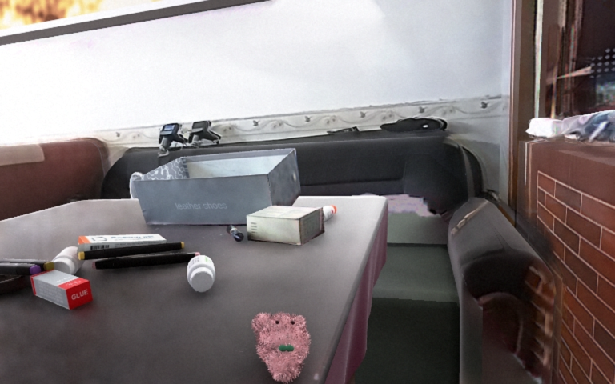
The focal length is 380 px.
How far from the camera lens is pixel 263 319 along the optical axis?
316mm

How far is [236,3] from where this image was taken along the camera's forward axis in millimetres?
2030

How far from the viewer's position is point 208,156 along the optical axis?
3.035 ft

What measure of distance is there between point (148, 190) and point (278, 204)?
0.270 metres

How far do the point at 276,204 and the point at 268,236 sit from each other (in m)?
0.113

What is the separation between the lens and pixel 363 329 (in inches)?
21.57

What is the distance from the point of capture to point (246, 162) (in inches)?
35.68

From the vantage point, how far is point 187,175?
0.957 meters

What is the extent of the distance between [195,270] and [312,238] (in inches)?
9.07

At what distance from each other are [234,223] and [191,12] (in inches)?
71.21

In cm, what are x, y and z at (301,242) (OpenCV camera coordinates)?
(-1.0, 8.0, 60.4)

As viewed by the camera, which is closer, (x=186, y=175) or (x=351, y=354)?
(x=351, y=354)

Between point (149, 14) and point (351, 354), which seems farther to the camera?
point (149, 14)

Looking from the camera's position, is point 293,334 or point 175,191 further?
point 175,191

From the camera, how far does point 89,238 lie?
561 mm

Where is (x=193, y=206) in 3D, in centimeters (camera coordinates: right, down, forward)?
(-22.8, 3.0, 75.6)

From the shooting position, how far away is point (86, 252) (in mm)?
530
